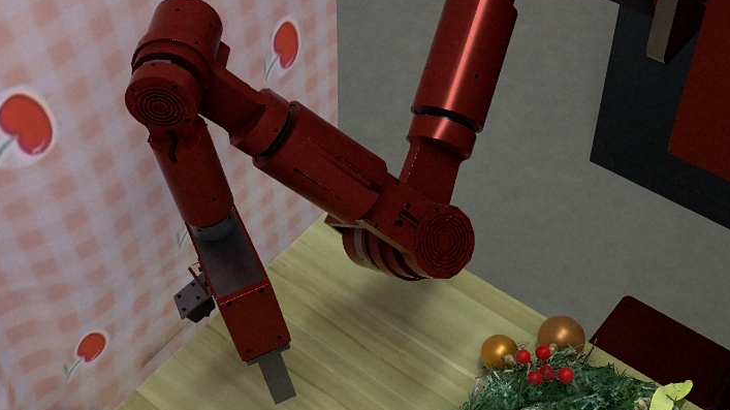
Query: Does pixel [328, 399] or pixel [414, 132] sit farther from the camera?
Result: pixel [328, 399]
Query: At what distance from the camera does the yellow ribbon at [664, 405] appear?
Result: 89.3 centimeters
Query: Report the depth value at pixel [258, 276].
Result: 73.1 centimeters
